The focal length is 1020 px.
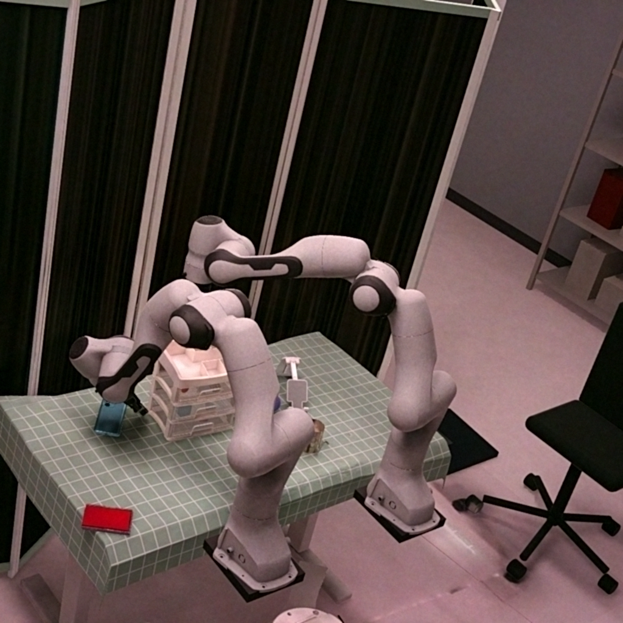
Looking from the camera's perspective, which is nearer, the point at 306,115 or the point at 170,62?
the point at 170,62

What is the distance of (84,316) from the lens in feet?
10.127

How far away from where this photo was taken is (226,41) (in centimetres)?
302.9

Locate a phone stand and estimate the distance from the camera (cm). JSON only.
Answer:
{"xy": [298, 389], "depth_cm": 316.0}

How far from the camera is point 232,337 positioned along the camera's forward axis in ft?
7.602

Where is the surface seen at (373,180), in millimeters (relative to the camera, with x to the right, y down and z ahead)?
(216, -459, 3561)

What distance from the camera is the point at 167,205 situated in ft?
10.583

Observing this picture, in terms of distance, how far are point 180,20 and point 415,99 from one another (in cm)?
91.9

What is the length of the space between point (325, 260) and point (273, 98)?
843 millimetres

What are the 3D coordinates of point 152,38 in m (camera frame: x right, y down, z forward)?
(-0.443, -0.759, 2.830)

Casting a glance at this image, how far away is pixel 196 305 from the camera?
234.9 cm

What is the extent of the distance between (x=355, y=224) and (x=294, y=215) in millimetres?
249

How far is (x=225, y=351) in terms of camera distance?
2333 millimetres

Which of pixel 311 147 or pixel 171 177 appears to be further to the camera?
pixel 311 147

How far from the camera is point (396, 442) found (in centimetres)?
272.3

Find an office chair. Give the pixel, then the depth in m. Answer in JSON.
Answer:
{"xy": [592, 444], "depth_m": 3.817}

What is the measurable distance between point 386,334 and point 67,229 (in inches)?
61.88

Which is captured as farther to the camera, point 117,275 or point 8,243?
point 117,275

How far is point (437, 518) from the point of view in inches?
110.39
